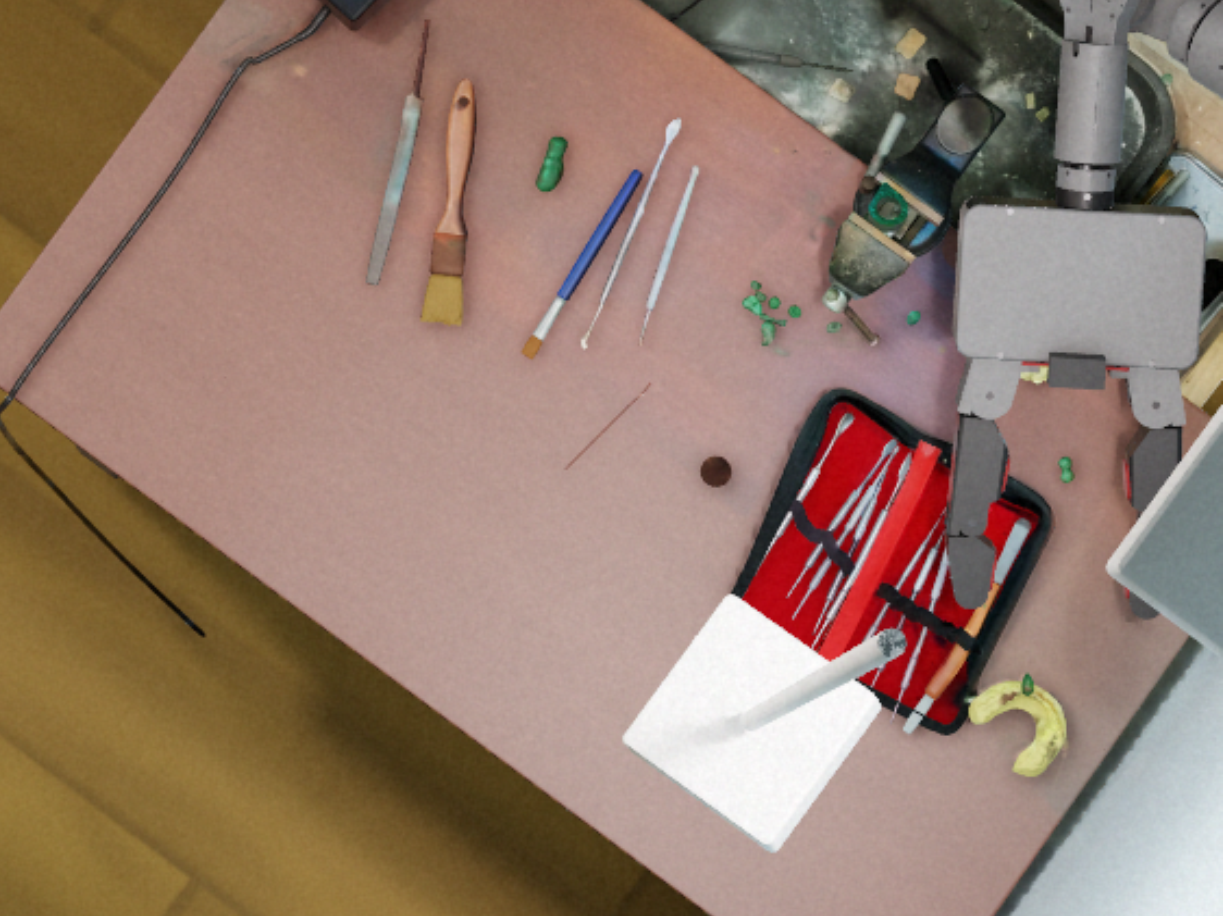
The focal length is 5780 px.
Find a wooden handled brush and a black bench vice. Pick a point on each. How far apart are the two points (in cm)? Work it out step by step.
Wooden handled brush: pixel (434, 307), depth ≈ 442.2 cm
Black bench vice: pixel (965, 112), depth ≈ 436.1 cm
Gap in the image plane ≈ 42.7 cm
Depth gap = 442.2 − 436.1 = 6.1 cm
Straight-line distance = √(gap in the image plane² + depth gap²) = √(42.7² + 6.1²) = 43.1 cm
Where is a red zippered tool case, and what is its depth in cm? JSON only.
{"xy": [1013, 505], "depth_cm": 440.8}
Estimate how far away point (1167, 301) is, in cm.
418.7
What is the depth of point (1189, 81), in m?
4.651
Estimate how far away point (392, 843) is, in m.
5.257
